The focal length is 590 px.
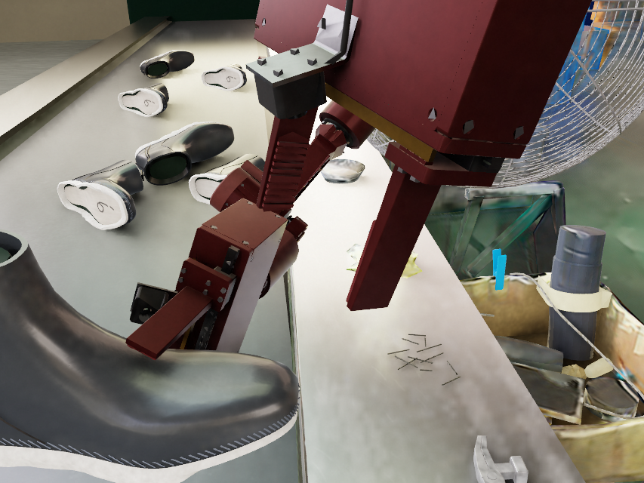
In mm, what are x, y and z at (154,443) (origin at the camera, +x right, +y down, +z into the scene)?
(-97, 117, 338)

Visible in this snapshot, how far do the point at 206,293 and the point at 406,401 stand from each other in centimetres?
25.9

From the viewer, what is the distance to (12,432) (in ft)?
1.144

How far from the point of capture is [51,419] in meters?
0.343

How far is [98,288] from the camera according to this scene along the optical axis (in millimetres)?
848

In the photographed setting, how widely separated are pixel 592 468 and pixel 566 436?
67 millimetres

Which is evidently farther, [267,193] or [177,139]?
[177,139]

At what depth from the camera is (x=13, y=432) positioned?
1.143 feet

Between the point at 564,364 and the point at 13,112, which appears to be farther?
the point at 13,112

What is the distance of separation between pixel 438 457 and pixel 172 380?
0.267 meters

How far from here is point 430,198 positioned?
0.250m

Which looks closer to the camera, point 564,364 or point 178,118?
point 564,364

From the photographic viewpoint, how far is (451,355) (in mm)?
644

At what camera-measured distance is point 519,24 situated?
0.630 feet

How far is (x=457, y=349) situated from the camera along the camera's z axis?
654mm

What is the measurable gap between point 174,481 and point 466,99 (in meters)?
0.279

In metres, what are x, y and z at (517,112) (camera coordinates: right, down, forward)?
(0.070, -0.046, 0.213)
